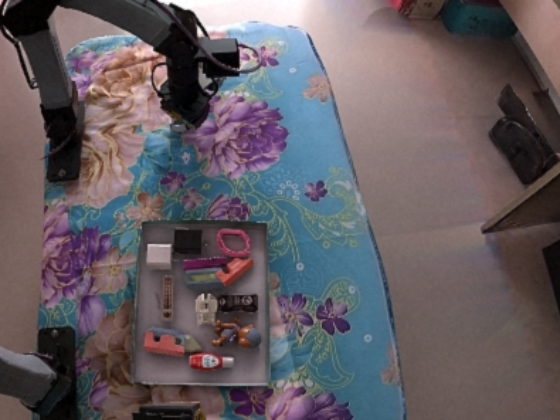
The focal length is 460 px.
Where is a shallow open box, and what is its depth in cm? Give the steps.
Position in the image: (170, 368)
Edge pixels: (200, 218), (200, 385)
Size in pixels = 385 - 218 = 167 px
Actual size ≈ 30.4 cm
Depth = focal length * actual size / size in pixels = 460 * 30.4 / 167 = 83.7 cm
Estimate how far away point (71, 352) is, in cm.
76.3
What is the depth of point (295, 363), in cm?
79.9
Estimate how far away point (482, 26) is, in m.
1.606
